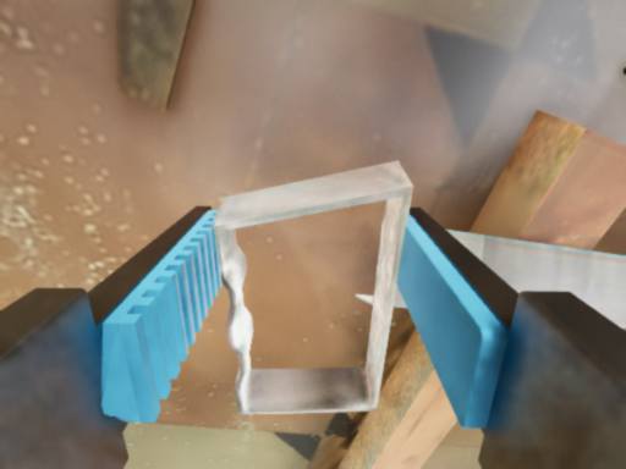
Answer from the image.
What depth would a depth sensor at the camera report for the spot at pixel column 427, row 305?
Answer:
I'd estimate 6.1 cm.
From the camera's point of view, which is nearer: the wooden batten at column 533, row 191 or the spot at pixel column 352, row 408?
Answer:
The spot at pixel column 352, row 408, it seems.
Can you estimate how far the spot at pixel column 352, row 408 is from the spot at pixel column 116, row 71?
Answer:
Estimated: 15.2 cm.
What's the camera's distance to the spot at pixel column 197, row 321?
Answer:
6.6 cm from the camera.
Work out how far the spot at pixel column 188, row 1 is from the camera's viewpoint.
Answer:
12.9 cm or so.
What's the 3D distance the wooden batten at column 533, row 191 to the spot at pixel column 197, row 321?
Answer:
About 15.8 cm, straight-line.
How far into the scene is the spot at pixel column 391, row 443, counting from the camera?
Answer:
Approximately 25.4 cm.
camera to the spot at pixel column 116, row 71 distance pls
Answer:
Looks like 14.0 cm.
